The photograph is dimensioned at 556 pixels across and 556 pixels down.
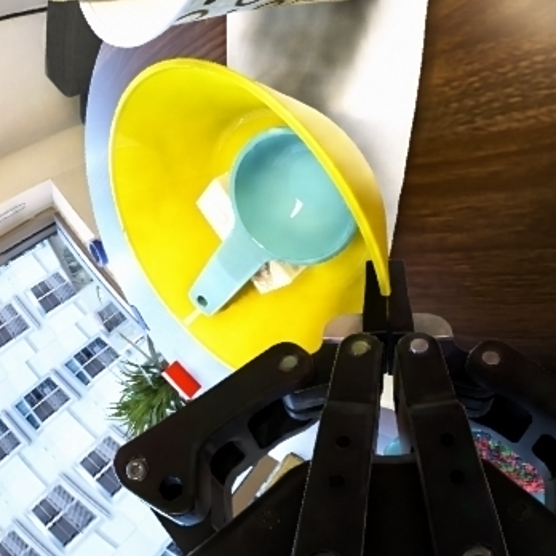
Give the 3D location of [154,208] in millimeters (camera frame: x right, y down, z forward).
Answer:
(-79, -40, 217)

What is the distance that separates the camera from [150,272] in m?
0.230

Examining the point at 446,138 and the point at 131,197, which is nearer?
the point at 446,138

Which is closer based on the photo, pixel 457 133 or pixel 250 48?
pixel 457 133

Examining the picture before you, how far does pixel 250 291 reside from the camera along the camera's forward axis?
0.240 meters

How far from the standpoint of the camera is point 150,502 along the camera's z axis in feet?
0.216

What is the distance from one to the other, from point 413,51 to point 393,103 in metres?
0.026

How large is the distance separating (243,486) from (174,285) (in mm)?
891

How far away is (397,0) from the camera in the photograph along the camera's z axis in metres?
0.120

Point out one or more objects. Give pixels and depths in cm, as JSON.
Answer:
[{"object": "potted green plant", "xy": [136, 408], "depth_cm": 92.3}]

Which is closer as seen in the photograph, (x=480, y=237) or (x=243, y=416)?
(x=243, y=416)

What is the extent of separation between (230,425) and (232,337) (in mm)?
149

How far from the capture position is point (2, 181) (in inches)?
45.59

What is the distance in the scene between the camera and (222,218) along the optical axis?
196mm

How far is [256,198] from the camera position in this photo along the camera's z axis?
0.580 ft

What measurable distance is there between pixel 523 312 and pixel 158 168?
0.231 meters

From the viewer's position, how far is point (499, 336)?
195 millimetres

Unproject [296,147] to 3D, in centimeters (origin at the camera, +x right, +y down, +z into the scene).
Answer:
(0.8, -6.2, 16.6)
